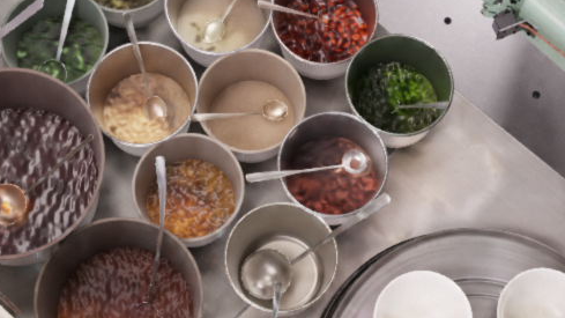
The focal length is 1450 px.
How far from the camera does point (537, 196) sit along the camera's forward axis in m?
1.84

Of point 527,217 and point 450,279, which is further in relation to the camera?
point 527,217

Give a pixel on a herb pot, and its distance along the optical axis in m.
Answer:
(425, 56), 1.821 m

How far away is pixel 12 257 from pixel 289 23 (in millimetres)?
471

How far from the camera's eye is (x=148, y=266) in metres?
1.78

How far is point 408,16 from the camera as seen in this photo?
7.708 ft

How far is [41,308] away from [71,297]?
3.05 inches

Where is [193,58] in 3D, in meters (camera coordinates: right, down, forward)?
(-0.115, -0.130, 1.871)

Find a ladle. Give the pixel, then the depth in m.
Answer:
[8, 196], 1.789 m

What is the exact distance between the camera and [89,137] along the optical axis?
1.72m

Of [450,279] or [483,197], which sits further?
[483,197]

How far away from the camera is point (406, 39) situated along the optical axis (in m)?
1.81

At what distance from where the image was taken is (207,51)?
70.56 inches

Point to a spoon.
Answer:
[269,111]

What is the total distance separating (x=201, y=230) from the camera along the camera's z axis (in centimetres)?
179.7

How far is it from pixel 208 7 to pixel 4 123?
0.30 m

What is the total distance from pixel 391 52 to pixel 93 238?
0.44 m

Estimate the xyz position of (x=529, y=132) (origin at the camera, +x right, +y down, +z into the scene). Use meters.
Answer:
(0.392, -0.042, 2.292)

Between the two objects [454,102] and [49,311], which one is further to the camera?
[454,102]

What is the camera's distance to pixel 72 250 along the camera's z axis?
173.2 centimetres
